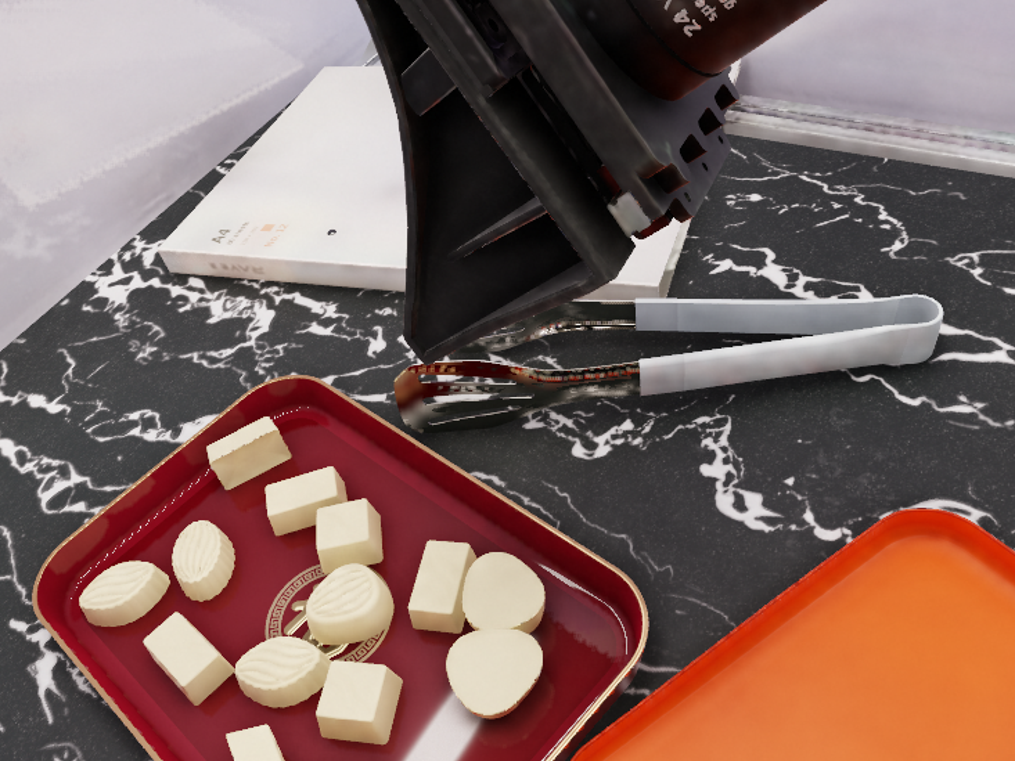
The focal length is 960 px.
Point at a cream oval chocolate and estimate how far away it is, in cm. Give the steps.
Location: (112, 601)
Edges: (86, 616), (161, 570)
Size in the image = √((161 − 86)² + (616 − 570)²) = 88 px
Actual size ≈ 3.8 cm
Distance = focal length × actual size / size in the image = 960 × 3.8 / 88 = 41.5 cm
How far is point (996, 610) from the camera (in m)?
0.345
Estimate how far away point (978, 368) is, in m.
0.418
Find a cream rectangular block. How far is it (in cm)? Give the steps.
Location: (197, 656)
Edges: (158, 626), (215, 688)
Size in the image = √((215 − 158)² + (688 − 626)²) = 84 px
Actual size ≈ 3.6 cm
Distance = focal length × actual size / size in the image = 960 × 3.6 / 84 = 41.1 cm
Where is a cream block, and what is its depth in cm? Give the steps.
Location: (366, 686)
Edges: (349, 740), (367, 664)
Size in the image = √((367 − 349)² + (740 − 664)²) = 78 px
Actual size ≈ 2.9 cm
Distance = focal length × actual size / size in the image = 960 × 2.9 / 78 = 35.7 cm
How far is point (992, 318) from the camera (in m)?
0.434
